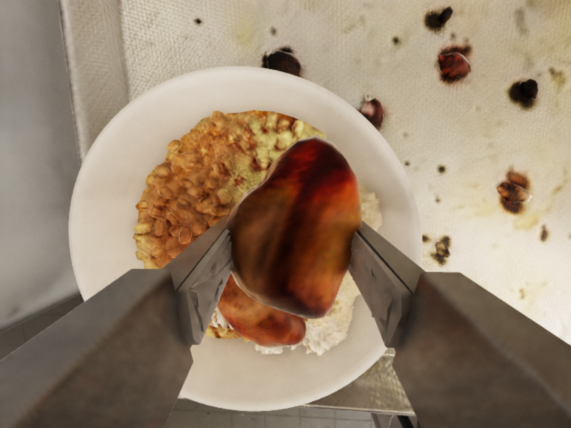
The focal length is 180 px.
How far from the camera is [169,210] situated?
110mm

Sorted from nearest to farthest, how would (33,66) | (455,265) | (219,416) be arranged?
(455,265), (33,66), (219,416)

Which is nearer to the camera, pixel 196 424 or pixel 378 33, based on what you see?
pixel 378 33

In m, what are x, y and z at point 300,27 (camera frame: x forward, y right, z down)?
(0.119, 0.010, -0.124)

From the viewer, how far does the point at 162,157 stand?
4.10 inches

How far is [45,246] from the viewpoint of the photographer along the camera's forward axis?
27.0cm

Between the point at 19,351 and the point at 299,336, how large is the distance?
0.350 ft

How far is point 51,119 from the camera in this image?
0.912 ft

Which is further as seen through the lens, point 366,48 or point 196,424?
point 196,424

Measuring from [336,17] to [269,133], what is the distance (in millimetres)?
99

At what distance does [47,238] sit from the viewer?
27.2cm

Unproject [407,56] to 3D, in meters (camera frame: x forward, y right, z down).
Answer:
(0.119, 0.080, -0.104)

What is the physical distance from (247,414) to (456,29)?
1.56 meters

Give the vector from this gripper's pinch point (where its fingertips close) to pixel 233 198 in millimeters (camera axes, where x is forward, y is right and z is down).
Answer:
(36, -33, -18)

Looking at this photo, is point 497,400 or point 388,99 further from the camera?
point 388,99

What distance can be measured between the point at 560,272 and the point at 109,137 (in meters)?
0.30

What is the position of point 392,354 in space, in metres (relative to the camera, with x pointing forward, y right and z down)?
(0.149, 0.089, 0.116)

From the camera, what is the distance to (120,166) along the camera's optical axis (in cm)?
9.4

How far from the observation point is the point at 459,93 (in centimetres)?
12.0

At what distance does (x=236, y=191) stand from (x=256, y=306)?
0.07m

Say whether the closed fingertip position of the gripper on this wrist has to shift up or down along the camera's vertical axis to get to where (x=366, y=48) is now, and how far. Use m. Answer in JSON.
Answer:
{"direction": "up", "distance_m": 0.119}

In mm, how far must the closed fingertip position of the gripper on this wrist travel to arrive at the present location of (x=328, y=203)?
25

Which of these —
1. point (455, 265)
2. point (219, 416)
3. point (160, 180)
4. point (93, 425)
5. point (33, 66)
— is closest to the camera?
point (93, 425)

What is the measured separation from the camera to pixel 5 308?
23.2cm

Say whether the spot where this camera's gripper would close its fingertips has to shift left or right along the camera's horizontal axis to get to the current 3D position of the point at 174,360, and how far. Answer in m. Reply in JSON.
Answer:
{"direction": "left", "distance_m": 0.023}

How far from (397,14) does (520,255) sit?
189mm

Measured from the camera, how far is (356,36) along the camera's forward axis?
11.8 cm
